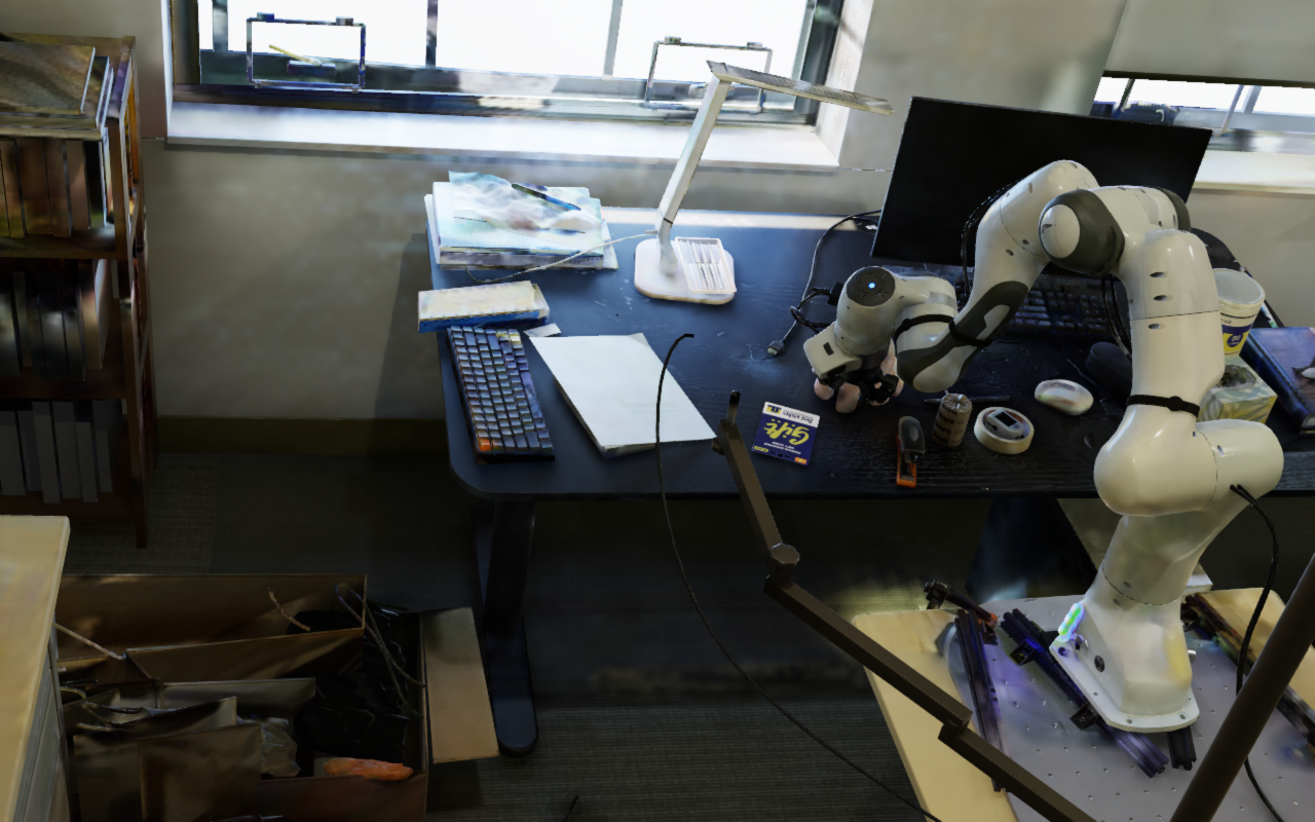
> In this image, is the keyboard at column 489, row 364 narrower than 0.051m? True or false?
false
